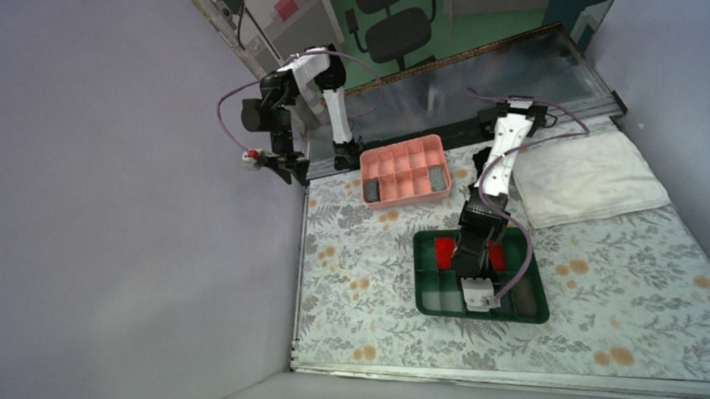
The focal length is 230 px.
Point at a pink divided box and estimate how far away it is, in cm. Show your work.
Position in the image: (406, 168)
Edge pixels: (361, 185), (447, 164)
Size in the image = √((447 − 361)² + (185 − 164)²) = 89 px
Actual size ≈ 31.8 cm
Depth = focal length × actual size ÷ size in the image = 230 × 31.8 ÷ 89 = 82.2 cm
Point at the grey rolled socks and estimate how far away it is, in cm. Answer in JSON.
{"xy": [433, 172], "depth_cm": 79.7}
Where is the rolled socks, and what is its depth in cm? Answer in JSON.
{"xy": [523, 294], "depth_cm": 57.9}
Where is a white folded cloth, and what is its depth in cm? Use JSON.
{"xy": [566, 181], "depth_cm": 68.5}
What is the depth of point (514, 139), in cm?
45.8
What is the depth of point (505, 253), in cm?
67.9
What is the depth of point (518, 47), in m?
0.964
